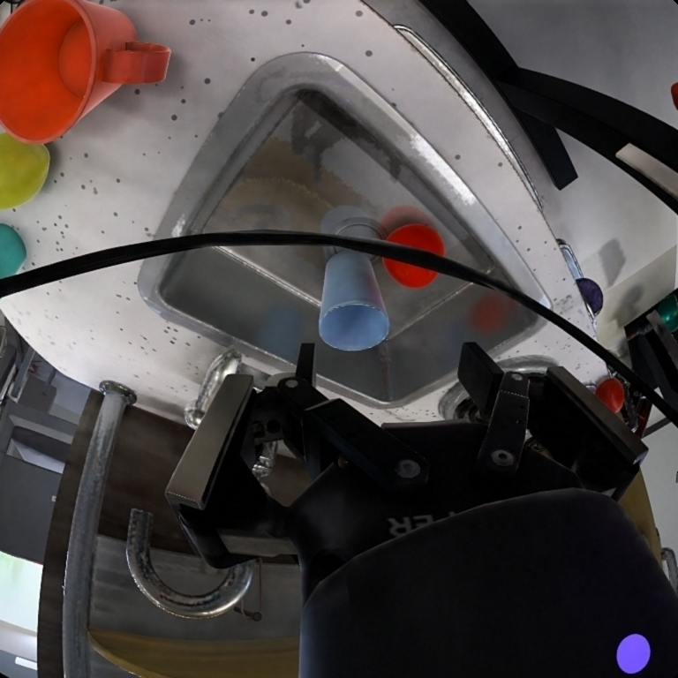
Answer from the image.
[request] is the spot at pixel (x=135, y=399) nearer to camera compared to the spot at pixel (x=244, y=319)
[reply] No
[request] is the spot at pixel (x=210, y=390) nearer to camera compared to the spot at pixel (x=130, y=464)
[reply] Yes
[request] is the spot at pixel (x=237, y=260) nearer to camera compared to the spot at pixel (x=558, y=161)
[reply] Yes
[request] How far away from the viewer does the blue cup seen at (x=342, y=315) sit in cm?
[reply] 25.5 centimetres
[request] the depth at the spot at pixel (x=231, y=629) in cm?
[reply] 22.2 centimetres
